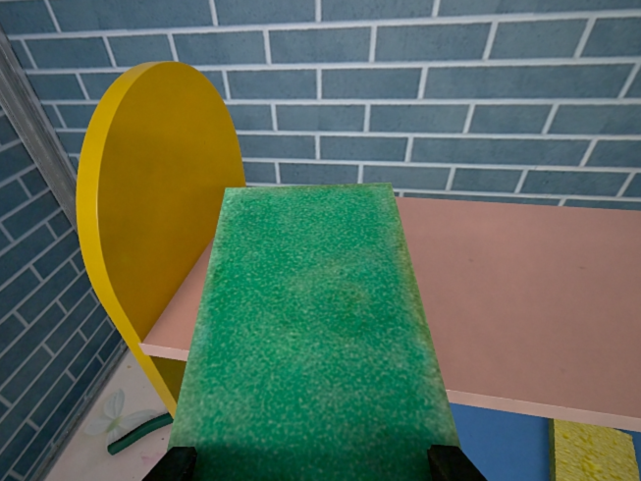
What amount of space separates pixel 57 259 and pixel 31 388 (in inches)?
8.52

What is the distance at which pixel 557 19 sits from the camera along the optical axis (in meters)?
0.364

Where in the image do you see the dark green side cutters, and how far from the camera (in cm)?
[134,435], 50.3 cm

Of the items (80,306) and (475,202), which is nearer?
(475,202)

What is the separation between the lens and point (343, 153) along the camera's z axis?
1.559ft

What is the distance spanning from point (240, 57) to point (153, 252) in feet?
1.060

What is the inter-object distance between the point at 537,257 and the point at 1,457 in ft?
2.468

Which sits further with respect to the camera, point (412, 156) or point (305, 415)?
point (412, 156)

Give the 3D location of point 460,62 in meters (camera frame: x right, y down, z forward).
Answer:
(0.157, -0.201, 0.395)

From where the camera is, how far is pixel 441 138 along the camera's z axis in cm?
44.8

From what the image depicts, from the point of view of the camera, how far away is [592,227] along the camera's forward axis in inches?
11.28

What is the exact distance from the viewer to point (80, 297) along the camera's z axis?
0.600 meters

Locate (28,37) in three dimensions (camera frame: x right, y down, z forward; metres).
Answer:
(-0.391, -0.270, 0.431)

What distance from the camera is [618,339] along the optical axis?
0.642 ft

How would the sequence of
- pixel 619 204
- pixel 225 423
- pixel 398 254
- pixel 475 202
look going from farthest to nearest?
1. pixel 619 204
2. pixel 475 202
3. pixel 398 254
4. pixel 225 423

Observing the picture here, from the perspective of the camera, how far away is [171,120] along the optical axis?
0.205 meters

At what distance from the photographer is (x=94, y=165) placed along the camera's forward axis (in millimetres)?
151

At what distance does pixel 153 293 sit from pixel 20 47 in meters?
0.491
